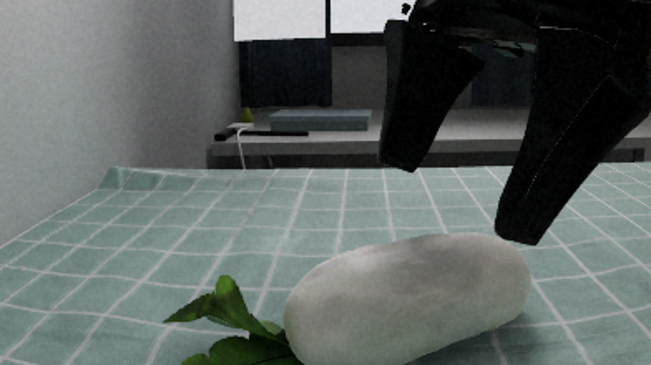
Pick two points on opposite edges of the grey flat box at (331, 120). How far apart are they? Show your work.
Physical size: about 20.5 cm
Opposite edges: (269, 120), (369, 120)
Apparent size = 369 - 269 = 100 px
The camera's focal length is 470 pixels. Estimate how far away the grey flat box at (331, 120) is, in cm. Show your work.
Distance from the camera = focal length * physical size / apparent size = 470 * 20.5 / 100 = 96.3 cm
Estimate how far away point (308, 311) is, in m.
0.169
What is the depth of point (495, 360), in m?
0.188
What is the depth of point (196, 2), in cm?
77.6
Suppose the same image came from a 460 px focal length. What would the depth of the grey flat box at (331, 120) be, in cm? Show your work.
Distance from the camera = focal length * physical size / apparent size = 460 * 20.5 / 100 = 94.3 cm
